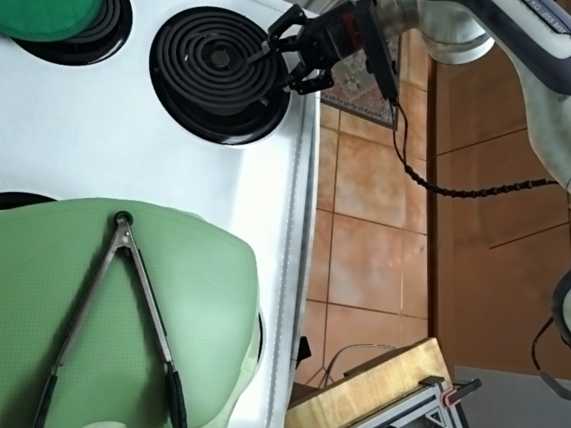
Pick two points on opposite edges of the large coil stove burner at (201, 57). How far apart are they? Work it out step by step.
Actual span ≈ 18.9 cm
Endpoints: (156, 52), (276, 67)
Span in pixels = √((276 - 156)² + (67 - 52)²) = 121 px
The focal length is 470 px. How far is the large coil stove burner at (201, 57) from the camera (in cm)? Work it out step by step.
Distance = focal length · actual span / span in pixels = 470 · 18.9 / 121 = 73.4 cm
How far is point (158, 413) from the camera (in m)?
0.39
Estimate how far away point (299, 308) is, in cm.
79.9
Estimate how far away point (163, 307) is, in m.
0.41
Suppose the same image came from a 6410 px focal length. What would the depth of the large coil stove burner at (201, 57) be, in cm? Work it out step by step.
Distance = focal length · actual span / span in pixels = 6410 · 18.9 / 121 = 1001.2 cm
